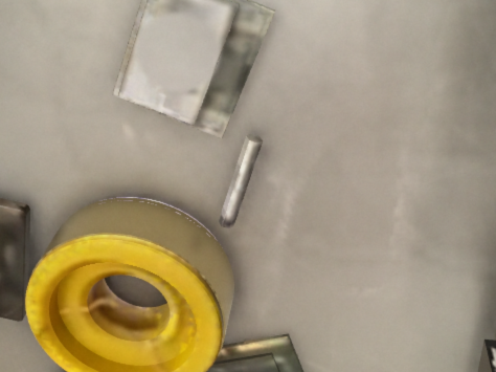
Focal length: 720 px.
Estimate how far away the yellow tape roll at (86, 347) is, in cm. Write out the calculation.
Real size ≈ 4.3 cm
Edges: (32, 270), (227, 319)
Apparent size = √((227 − 32)² + (319 − 270)²) = 201 px
Distance from the camera = focal length × real size / apparent size = 720 × 4.3 / 201 = 15.4 cm
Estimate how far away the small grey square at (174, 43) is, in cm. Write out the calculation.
Real size ≈ 2.4 cm
Edges: (132, 27), (248, 73)
Apparent size = √((248 − 132)² + (73 − 27)²) = 125 px
Distance from the camera = focal length × real size / apparent size = 720 × 2.4 / 125 = 13.8 cm
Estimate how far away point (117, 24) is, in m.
0.142
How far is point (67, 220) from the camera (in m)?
0.163
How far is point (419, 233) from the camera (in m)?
0.156
